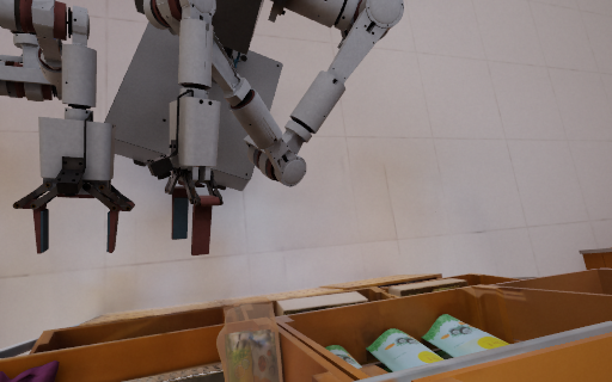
Prompt: Guess how far the spot at x=245, y=162 is from the lens. Measure in metres. Digits only.
Response: 1.39

Prompt: Please tell me the depth of the spot at x=79, y=88 as seen from the camera. Measure in metres. Digits only.
Response: 0.47

Prompt: Could you check if the spot at x=164, y=66 is closer to the camera than 2 m? (Y/N)
Response: Y

Prompt: Looking at this photo, what's the depth of the spot at x=270, y=87 in metres? Digits only.
Response: 1.51

Prompt: Guess how far the spot at x=286, y=309 is from the lens. Measure in metres. Digits only.
Response: 1.04

Prompt: Depth of the spot at x=242, y=135 from the viewer in metres? Digits only.
Response: 1.41

Prompt: Compute the depth of the spot at x=195, y=104 in camera coordinates. Measure in metres. Digits only.
Response: 0.41

